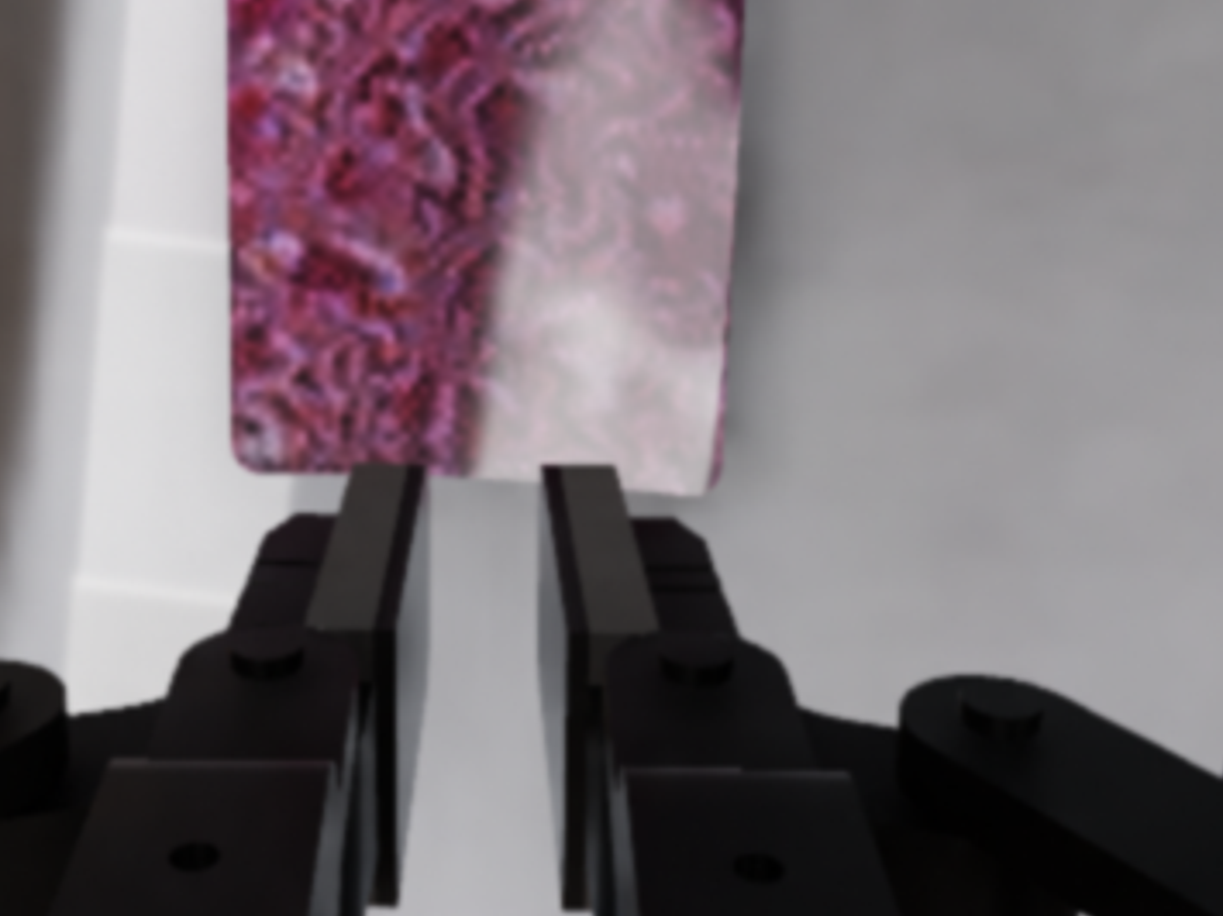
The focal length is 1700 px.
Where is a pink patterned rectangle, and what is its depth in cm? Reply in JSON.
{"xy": [521, 184], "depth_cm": 19.2}
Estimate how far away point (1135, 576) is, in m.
0.200
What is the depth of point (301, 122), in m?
0.191
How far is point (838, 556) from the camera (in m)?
0.201
